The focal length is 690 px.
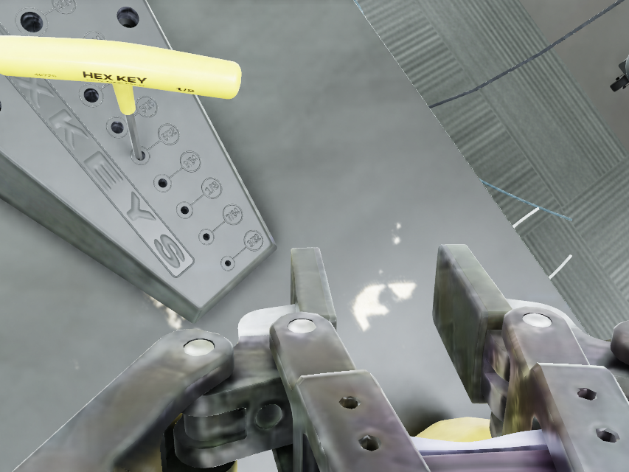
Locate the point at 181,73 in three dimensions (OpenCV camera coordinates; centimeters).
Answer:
(-4.3, -5.3, 22.3)

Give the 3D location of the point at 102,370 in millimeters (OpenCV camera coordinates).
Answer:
(-96, 61, 310)

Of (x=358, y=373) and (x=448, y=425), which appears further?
(x=448, y=425)

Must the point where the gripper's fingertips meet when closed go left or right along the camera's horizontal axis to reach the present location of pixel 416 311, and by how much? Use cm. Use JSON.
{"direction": "right", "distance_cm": 3.9}

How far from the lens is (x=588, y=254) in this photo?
135.9 cm

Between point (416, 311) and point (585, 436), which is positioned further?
point (416, 311)

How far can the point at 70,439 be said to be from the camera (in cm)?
9.5

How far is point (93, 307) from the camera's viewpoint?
316 millimetres

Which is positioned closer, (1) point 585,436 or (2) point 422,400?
(1) point 585,436

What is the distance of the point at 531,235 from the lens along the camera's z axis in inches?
52.22

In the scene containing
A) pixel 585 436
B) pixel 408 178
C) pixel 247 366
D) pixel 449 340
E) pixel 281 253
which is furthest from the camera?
pixel 408 178

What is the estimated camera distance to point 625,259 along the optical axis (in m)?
1.387

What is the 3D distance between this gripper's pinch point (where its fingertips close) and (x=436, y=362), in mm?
206

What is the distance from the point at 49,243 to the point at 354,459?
0.265m

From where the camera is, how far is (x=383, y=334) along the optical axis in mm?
360

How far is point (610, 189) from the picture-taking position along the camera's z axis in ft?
4.671

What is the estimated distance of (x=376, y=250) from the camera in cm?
37.2

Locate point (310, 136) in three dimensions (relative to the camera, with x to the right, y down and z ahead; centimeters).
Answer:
(-0.2, -5.5, 37.8)

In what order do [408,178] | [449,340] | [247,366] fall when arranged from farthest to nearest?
[408,178]
[449,340]
[247,366]

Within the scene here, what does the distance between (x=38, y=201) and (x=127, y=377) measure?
22.1 centimetres

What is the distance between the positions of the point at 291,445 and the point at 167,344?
3.0 cm

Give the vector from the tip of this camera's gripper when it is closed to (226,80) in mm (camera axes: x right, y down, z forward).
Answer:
(-44, -63, 54)

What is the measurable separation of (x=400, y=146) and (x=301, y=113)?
6.0 cm

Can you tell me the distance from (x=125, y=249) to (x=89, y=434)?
0.219 m

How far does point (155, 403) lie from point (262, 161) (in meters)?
0.269

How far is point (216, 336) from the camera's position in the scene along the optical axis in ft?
0.398

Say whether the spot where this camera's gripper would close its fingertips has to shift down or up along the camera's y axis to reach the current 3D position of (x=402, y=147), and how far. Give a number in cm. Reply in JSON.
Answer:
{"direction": "up", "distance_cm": 6.2}
